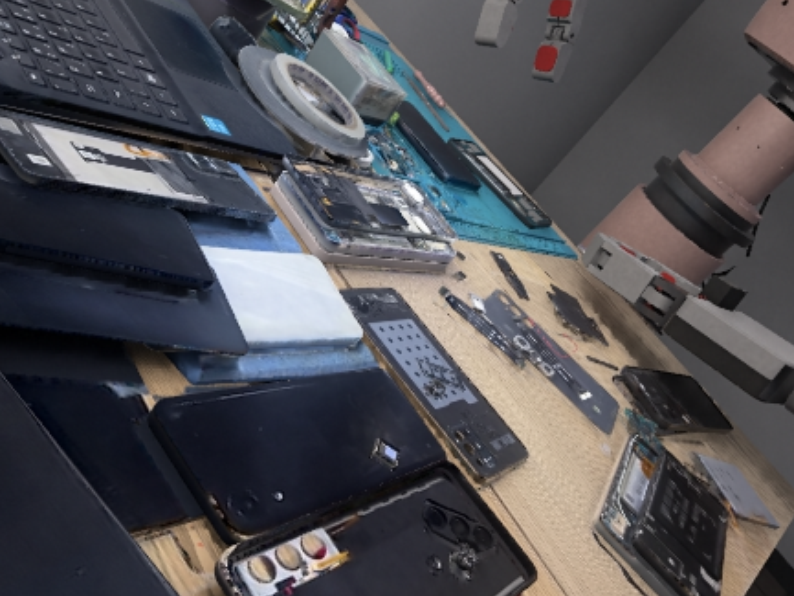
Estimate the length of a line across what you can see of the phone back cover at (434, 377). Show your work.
Physical size ≈ 16.3 cm
Edge pixels: (362, 287), (507, 469)
Size in pixels = √((507 - 362)² + (469 - 287)²) = 233 px
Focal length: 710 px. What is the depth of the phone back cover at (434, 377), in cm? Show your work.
Depth = focal length × physical size / size in pixels = 710 × 16.3 / 233 = 49.7 cm
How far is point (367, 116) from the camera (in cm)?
72.4
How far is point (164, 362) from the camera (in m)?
0.348
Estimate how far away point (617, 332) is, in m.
0.787
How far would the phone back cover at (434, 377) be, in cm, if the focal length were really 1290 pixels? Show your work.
Depth = focal length × physical size / size in pixels = 1290 × 16.3 / 233 = 90.2 cm
